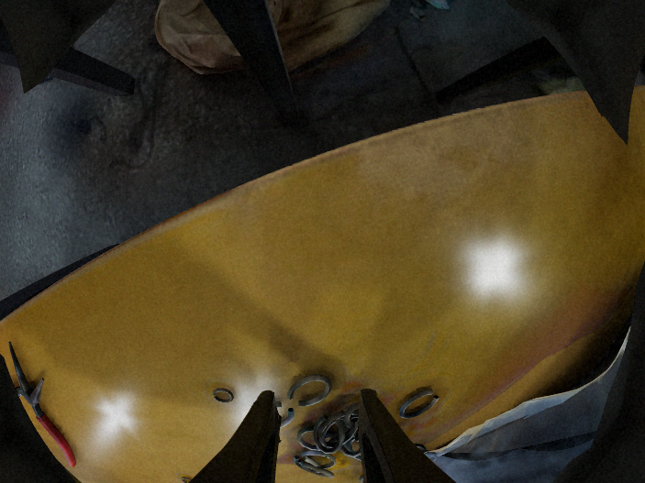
Find the depth of the red handled pliers located at (28, 390). Give it in millimeters. Answer: Roughly 95 mm
Report the depth value at the loose metal link located at (328, 379). Give it in millimeters. Answer: Roughly 98 mm
Given 210 mm, is the point at (598, 201) nearer the camera than that? Answer: Yes
Which is the more faraway one, the point at (39, 108) or the point at (527, 288)? Answer: The point at (39, 108)
Is the point at (300, 71) more remote from the camera than the point at (102, 290)? Answer: Yes
Which has the lower depth value, the point at (478, 386) or the point at (242, 71)? Answer: The point at (478, 386)
